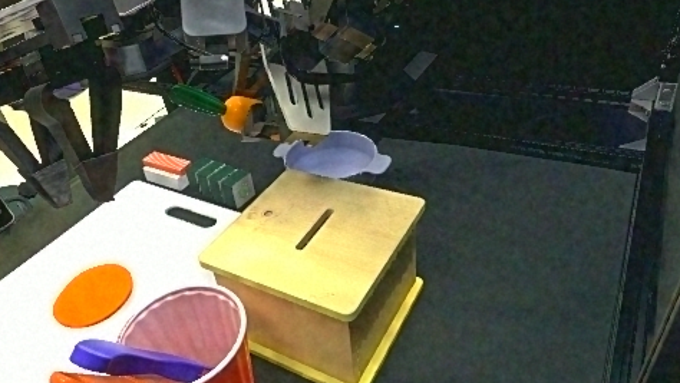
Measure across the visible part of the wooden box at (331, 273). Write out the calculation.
Physical size: about 19.1 cm
Endpoints: (228, 226), (410, 309)
Size in pixels = sqrt((410 - 228)^2 + (309 - 226)^2) = 200 px
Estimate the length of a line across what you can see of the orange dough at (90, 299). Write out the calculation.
Physical size: about 8.9 cm
Endpoints: (64, 326), (124, 266)
Size in pixels = sqrt((124 - 64)^2 + (326 - 266)^2) = 85 px
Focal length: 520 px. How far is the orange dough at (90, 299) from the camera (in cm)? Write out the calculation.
Distance from the camera = focal length * physical size / size in pixels = 520 * 8.9 / 85 = 54.4 cm
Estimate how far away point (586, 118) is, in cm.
73.4
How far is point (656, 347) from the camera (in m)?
0.250
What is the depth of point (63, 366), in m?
0.501
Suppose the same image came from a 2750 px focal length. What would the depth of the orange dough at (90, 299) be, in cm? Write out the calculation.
Distance from the camera = focal length * physical size / size in pixels = 2750 * 8.9 / 85 = 287.9 cm
